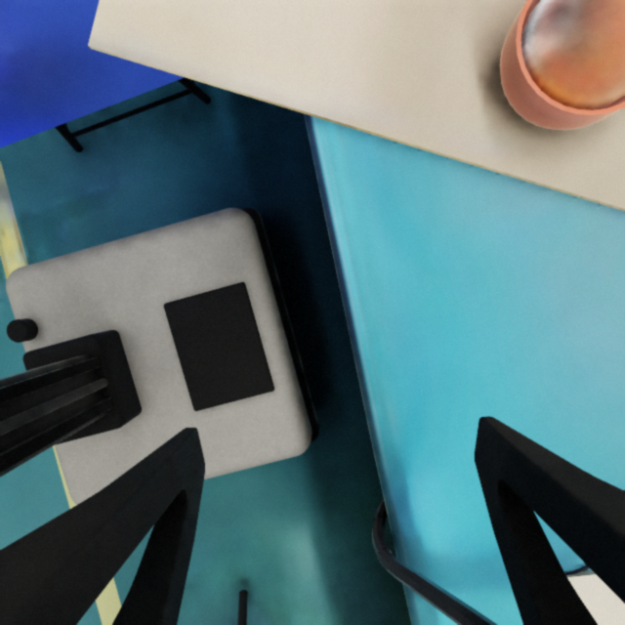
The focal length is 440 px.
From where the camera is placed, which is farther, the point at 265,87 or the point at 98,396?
the point at 98,396

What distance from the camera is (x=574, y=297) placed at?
206 millimetres

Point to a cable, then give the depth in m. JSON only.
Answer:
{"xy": [408, 577], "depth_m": 0.182}

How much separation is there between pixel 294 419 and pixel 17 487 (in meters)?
0.720

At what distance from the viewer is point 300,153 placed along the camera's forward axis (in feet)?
3.088

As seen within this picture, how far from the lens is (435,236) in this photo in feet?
0.678

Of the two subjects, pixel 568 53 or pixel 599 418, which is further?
pixel 599 418

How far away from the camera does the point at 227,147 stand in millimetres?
946

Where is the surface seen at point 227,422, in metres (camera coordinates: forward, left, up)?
(0.787, 0.153, -0.197)

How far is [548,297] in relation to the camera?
0.207m

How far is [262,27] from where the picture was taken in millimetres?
200

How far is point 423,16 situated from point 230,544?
1073mm

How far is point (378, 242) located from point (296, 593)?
3.447 ft

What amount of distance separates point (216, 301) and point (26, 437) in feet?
1.122

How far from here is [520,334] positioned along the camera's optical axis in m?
0.208

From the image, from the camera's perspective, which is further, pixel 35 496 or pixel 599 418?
pixel 35 496

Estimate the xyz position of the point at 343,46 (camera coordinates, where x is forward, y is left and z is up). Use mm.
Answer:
(199, -14, 120)

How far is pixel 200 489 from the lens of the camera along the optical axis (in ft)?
0.362
